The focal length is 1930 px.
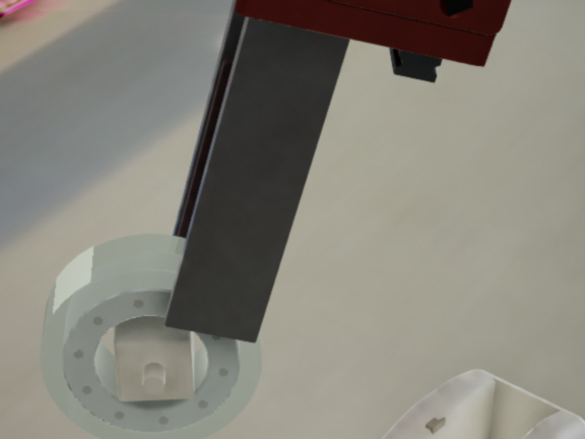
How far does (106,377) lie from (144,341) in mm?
17

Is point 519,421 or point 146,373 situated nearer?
point 146,373

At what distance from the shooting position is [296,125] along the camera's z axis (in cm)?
39.4

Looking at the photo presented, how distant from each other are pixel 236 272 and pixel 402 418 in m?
0.14

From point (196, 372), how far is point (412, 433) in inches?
4.16

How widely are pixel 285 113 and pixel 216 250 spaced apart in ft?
0.12

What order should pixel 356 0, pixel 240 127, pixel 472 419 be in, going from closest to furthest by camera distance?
pixel 356 0 < pixel 240 127 < pixel 472 419

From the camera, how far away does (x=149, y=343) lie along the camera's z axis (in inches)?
16.95

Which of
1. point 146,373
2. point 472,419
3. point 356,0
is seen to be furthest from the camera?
point 472,419

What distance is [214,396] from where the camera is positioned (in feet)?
1.44

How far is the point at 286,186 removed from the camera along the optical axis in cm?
40.2

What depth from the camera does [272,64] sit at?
386 mm

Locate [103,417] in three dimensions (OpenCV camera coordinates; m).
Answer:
(-0.043, 0.045, 0.442)

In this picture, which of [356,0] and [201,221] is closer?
[356,0]

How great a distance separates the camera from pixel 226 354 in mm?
434

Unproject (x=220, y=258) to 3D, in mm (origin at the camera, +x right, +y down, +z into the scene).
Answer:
(-15, 8, 412)

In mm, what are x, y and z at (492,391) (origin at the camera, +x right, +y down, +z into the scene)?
(57, 49, 553)

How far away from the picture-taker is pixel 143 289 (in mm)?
424

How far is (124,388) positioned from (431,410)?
0.13 metres

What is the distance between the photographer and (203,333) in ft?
1.41

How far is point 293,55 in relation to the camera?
38.5 cm

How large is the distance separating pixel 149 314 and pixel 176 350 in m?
0.01

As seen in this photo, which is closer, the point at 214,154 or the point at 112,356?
the point at 214,154
